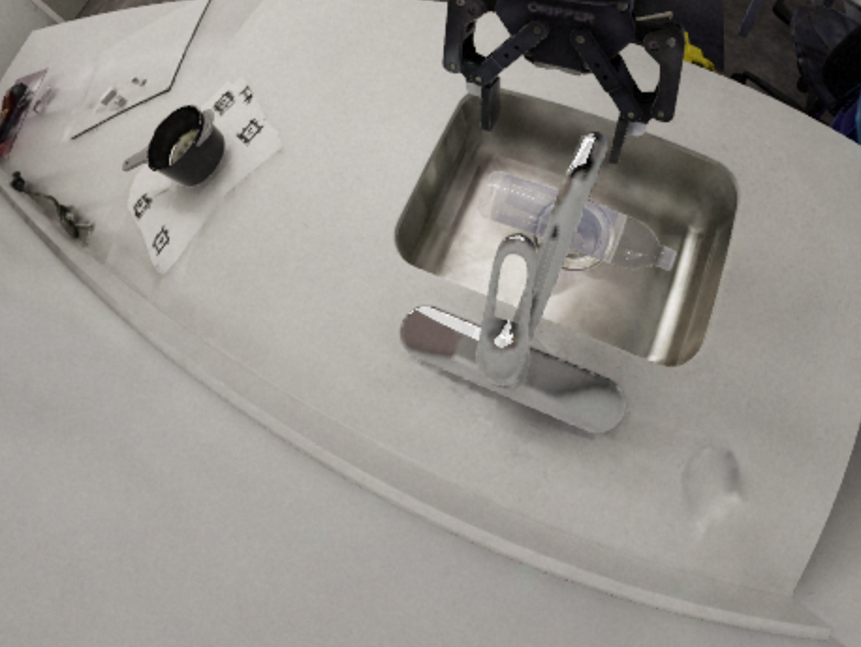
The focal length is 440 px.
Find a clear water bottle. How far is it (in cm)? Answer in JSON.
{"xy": [626, 241], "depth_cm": 54.3}
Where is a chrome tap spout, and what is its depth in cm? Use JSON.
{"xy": [578, 177], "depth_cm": 34.0}
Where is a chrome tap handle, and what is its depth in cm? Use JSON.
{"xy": [504, 358], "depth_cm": 35.4}
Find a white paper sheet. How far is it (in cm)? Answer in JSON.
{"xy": [245, 125], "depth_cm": 60.3}
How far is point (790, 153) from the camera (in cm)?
44.9
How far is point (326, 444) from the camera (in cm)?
38.3
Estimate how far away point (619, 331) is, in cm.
58.4
